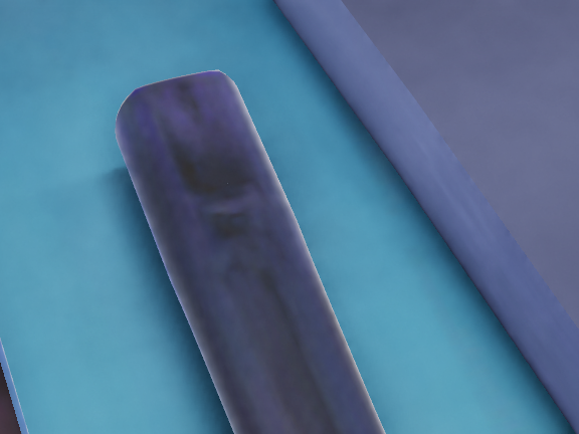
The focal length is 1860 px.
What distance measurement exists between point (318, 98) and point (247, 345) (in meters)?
0.104

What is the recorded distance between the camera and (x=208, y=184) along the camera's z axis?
437 millimetres

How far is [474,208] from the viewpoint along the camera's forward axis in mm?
442

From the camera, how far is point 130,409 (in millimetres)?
433

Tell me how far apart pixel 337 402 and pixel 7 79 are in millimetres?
146

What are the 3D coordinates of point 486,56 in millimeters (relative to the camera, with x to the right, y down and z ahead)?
(49, -40, 463)

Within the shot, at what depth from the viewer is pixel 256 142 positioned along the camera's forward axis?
1.473 feet

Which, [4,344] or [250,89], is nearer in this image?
[4,344]

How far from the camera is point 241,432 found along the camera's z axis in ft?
1.340

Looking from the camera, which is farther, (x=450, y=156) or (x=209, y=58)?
(x=209, y=58)

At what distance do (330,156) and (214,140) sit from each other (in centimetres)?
4.7

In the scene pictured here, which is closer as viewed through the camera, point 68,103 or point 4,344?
point 4,344

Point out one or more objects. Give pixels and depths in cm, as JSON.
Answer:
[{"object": "dark purple tube", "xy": [262, 348], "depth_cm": 40.9}]

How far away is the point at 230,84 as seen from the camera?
0.459 metres

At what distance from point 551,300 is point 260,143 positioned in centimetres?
8.2

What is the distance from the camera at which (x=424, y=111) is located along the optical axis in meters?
0.450

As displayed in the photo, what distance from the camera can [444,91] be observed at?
45.5cm

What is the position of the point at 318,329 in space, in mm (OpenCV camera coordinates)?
(6, 25, 413)
